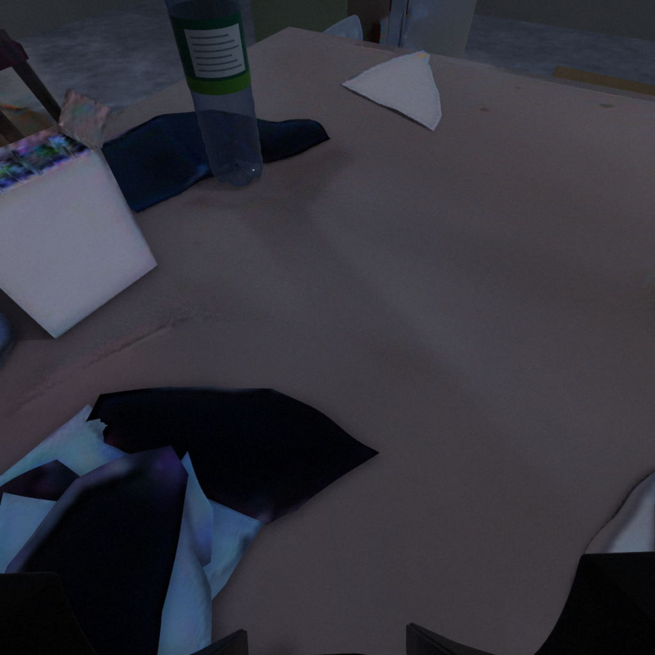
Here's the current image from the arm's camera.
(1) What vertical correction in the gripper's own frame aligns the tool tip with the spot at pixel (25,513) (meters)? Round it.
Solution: 0.01 metres down
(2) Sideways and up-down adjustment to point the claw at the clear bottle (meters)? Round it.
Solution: 0.11 metres to the left / 0.30 metres up
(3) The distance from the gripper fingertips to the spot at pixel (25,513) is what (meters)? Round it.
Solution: 0.19 metres
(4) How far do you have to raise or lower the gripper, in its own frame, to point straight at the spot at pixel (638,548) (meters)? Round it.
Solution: 0.04 metres down
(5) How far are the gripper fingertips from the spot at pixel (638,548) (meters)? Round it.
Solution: 0.22 metres
